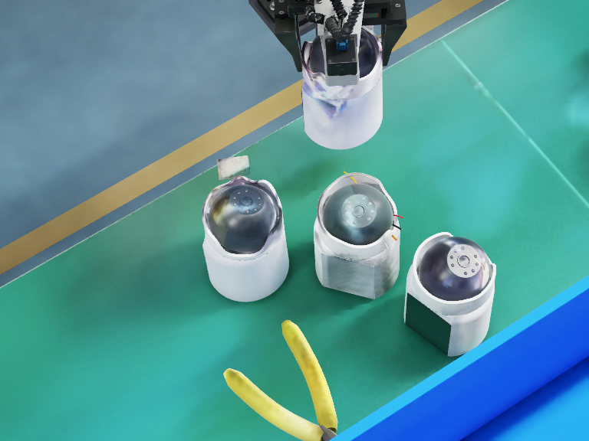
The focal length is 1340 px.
- Which sits closer to the camera, the surface at x=227, y=278 or the yellow handled pliers at x=295, y=429, in this frame?
= yellow handled pliers at x=295, y=429
- Is the separation between the surface at x=190, y=61 and the camera under 1.1 m? (yes/no)
= no
- Can you measure the white housing at x=379, y=263 to the yellow handled pliers at x=295, y=429? I need it in m. Just the number.
= 0.30
